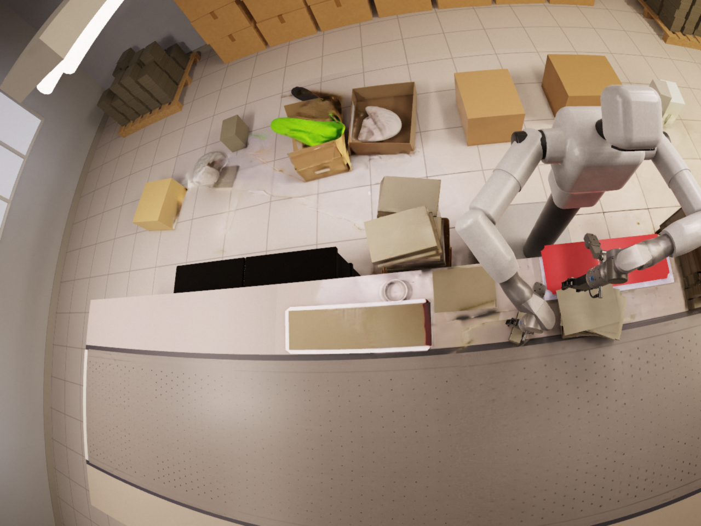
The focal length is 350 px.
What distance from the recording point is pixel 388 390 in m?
1.182

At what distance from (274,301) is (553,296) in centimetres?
110.1

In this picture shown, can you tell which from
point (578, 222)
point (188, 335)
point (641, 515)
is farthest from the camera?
point (578, 222)

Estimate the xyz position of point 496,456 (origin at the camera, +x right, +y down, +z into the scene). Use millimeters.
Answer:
(510, 674, 1002)

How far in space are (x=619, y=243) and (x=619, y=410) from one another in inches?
25.10

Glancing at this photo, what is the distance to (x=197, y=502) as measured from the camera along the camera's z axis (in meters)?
1.236

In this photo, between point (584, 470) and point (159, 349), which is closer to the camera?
point (584, 470)

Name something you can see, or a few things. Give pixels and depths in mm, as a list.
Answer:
- green bag [309,132]: 2205 mm
- flat beige panel [474,283]: 1204 mm
- carton [479,93]: 2000 mm
- beige cover [365,333]: 1262 mm
- brown cardboard box [333,162]: 2370 mm

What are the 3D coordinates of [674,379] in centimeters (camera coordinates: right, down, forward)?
(123.8, 44.7, 85.1)

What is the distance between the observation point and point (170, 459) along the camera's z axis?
133.7 cm

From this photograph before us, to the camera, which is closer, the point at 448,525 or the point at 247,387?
the point at 448,525

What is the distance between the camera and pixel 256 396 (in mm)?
1313

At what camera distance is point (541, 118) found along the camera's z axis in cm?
214.7

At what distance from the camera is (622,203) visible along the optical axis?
1813 mm

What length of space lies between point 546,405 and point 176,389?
1.581 metres

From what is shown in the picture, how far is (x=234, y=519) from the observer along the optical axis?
46.19 inches

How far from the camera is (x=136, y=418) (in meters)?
1.455

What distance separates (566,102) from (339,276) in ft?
6.219
